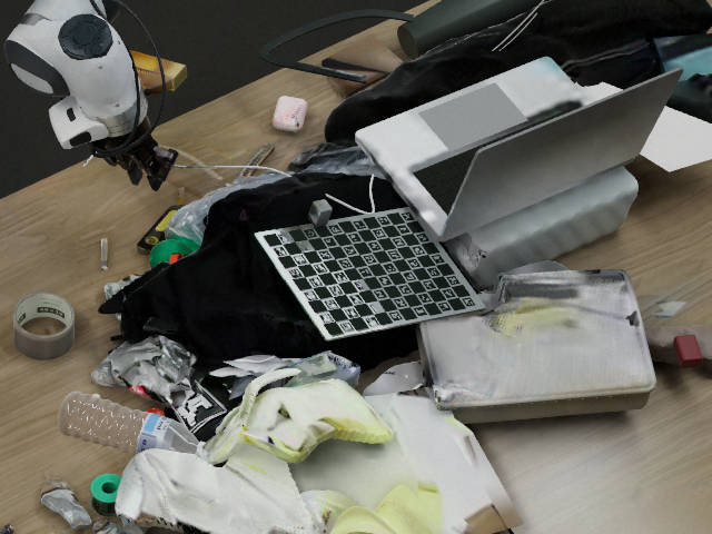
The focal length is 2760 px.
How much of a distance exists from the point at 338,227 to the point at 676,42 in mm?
700

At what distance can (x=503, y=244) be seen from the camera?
12.546ft

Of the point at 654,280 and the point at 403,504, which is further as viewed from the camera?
the point at 654,280

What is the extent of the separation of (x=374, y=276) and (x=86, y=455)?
0.46 meters

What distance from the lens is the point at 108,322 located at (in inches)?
149.63

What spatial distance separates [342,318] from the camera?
366.3 cm

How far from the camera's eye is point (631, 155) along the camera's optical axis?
12.842 feet

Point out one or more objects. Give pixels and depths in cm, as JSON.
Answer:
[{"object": "shallow rectangular box", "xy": [483, 363], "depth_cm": 369.0}, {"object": "calibration board", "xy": [404, 270], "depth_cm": 376.4}, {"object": "crumpled silver wrapper", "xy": [167, 363], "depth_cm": 369.2}, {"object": "crumpled cloth", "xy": [313, 412], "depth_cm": 356.6}, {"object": "clear plastic water bottle", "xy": [121, 433], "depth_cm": 360.6}, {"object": "laptop", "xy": [485, 170], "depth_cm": 367.1}]

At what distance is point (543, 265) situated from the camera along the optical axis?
3.86m

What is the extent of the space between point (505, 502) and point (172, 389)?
1.542 feet

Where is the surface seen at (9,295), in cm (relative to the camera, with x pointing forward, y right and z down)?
(382.0, -48.0, 3.9)

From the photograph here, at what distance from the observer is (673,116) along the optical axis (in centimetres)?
404.3

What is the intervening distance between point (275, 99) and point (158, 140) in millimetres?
198

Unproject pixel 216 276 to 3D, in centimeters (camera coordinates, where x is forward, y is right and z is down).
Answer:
(370.3, -18.8, 1.3)

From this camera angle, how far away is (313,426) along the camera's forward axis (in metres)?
3.54

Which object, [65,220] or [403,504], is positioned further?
[65,220]

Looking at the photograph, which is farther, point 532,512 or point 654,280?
point 654,280

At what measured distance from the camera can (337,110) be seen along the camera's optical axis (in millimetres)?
4037
